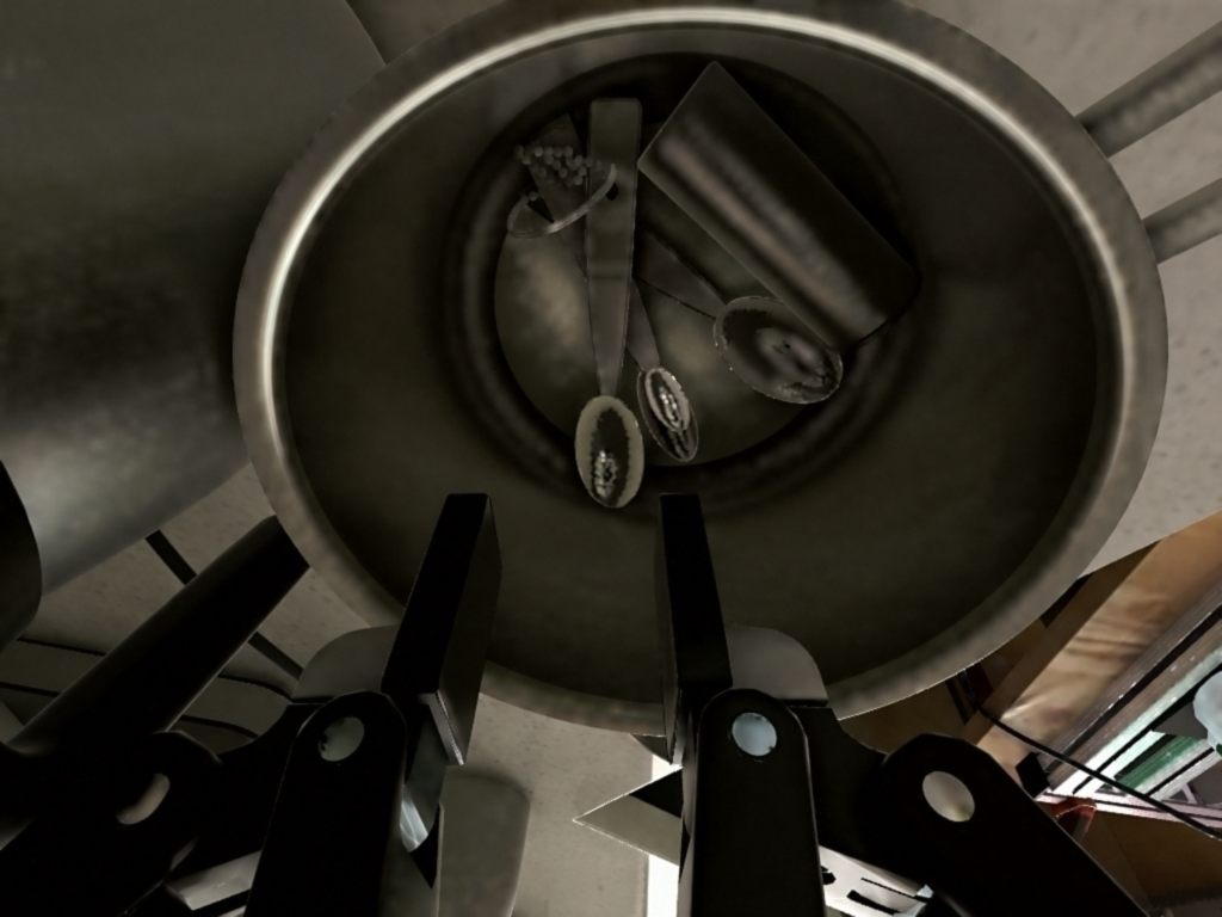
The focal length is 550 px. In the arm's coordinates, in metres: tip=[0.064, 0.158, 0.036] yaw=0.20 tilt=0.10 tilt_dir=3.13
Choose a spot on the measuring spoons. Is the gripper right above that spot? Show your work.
Measuring spoons: pixel (575, 194)
Where the gripper would land: (619, 325)
Gap right in the image: about -0.015 m
Gap up in the image: about 0.037 m
Image right, in the arm's axes = (cos(yaw), sin(yaw)) = (cos(0.20), sin(0.20)) = (0.980, 0.199)
Image up, in the arm's axes = (-sin(yaw), cos(yaw)) = (-0.199, 0.980)
Move = gap right * image right + gap up * image up = -0.015 * (0.980, 0.199) + 0.037 * (-0.199, 0.980) = (-0.022, 0.033) m
Goal = tip + move = (0.064, 0.158) + (-0.022, 0.033) = (0.042, 0.191) m
Length of the move = sqrt((-0.022)^2 + 0.033^2) = 0.040 m
Lined up (within 0.02 m)? 0.040 >= 0.02, so no
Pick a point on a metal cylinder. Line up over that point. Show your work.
Metal cylinder: pixel (720, 124)
Where the gripper would land: (619, 325)
Gap right in the image: about 0.025 m
Gap up in the image: about 0.058 m
Image right, in the arm's axes = (cos(yaw), sin(yaw)) = (cos(0.20), sin(0.20)) = (0.980, 0.199)
Image up, in the arm's axes = (-sin(yaw), cos(yaw)) = (-0.199, 0.980)
Move = gap right * image right + gap up * image up = 0.025 * (0.980, 0.199) + 0.058 * (-0.199, 0.980) = (0.013, 0.062) m
Goal = tip + move = (0.064, 0.158) + (0.013, 0.062) = (0.077, 0.220) m
Length of the move = sqrt(0.013^2 + 0.062^2) = 0.063 m
Lined up to begin with (within 0.02 m)? 0.063 >= 0.02, so no
